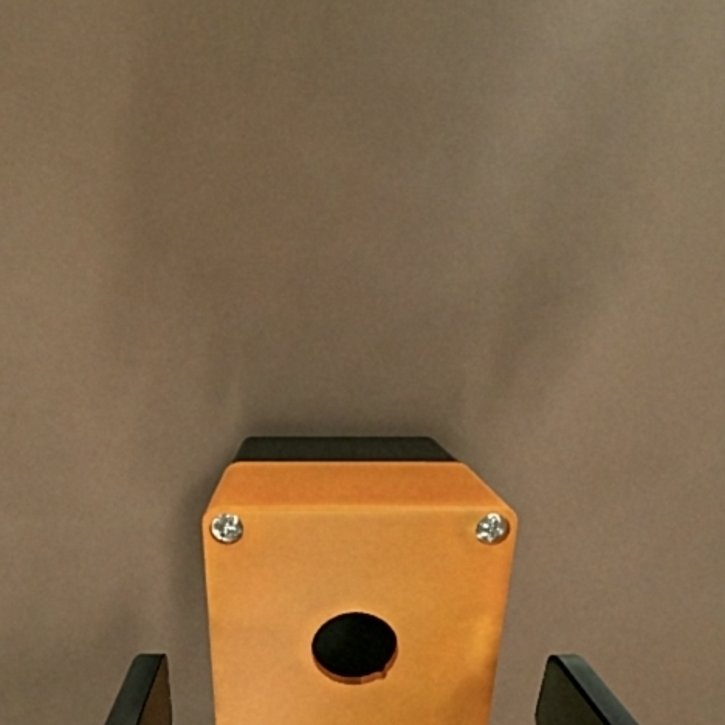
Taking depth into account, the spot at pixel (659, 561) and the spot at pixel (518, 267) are 5.0 in apart.
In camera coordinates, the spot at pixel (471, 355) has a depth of 6.6 in.
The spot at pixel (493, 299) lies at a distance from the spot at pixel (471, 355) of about 0.7 in.
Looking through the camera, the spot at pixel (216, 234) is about 6.0 in away.
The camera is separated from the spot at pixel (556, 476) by 6.9 in.
